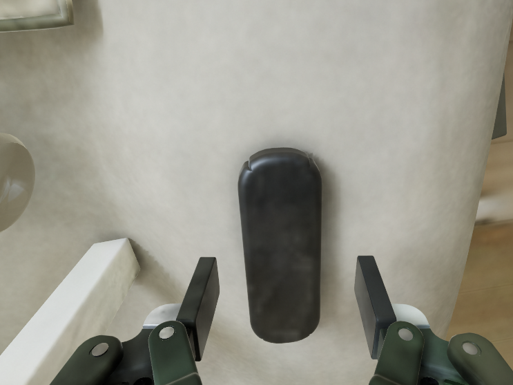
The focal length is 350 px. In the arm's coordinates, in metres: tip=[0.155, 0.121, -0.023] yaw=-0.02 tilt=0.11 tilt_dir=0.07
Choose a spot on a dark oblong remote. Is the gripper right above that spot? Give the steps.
Dark oblong remote: pixel (281, 175)
Where the gripper would land: (286, 256)
Offset right in the image ≈ -0.002 m
Offset up in the image ≈ 0.044 m
Image right, in the arm's axes = (cos(yaw), sin(yaw)) = (cos(-0.02), sin(-0.02)) = (1.000, -0.020)
Image up, in the arm's axes = (-sin(yaw), cos(yaw)) = (0.020, 1.000)
Move = offset right × image right + offset up × image up = -0.002 × (1.000, -0.020) + 0.044 × (0.020, 1.000) = (-0.001, 0.044) m
Goal = tip + move = (0.155, 0.121) + (-0.001, 0.044) = (0.154, 0.165) m
Distance to move = √((-0.001)² + 0.044²) = 0.044 m
Lined up (within 0.02 m)? 0.044 ≥ 0.02, so no
